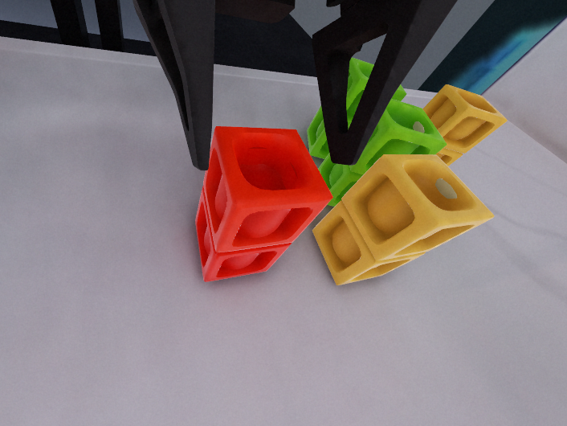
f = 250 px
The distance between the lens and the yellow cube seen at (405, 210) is 141 millimeters.
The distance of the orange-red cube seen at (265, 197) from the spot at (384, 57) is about 75 millimeters.
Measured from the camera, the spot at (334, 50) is 125 millimeters away.
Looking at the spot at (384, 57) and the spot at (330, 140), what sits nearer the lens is the spot at (384, 57).
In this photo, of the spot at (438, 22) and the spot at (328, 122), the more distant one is the spot at (328, 122).
